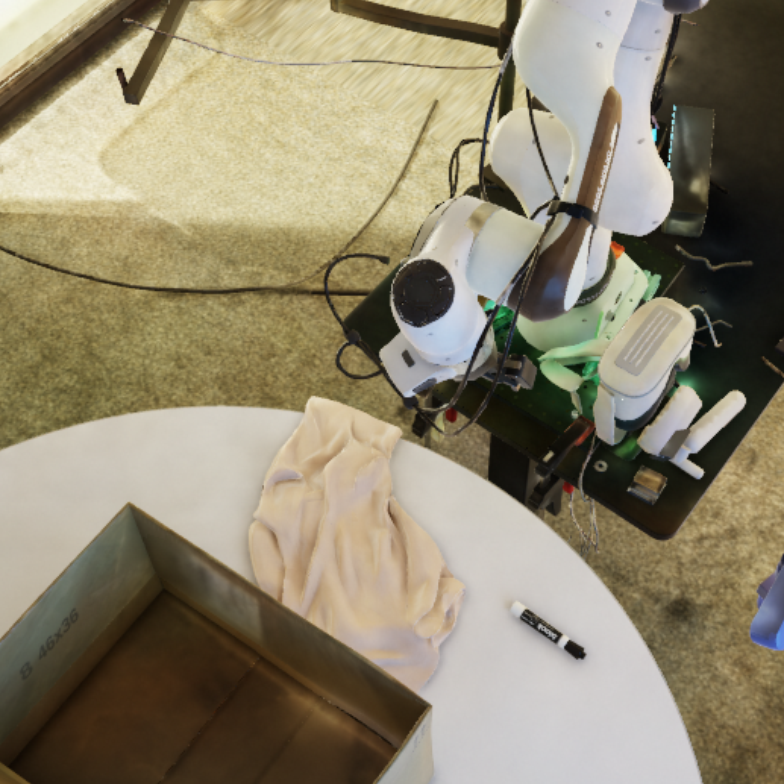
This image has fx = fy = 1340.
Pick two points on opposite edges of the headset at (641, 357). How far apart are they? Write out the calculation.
Physical size ≈ 22.1 cm
Endpoints: (573, 404), (695, 320)
Apparent size = √((695 - 573)² + (404 - 320)²) = 148 px
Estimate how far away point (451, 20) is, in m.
1.994
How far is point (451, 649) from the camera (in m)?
1.837
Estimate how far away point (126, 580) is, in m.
1.727
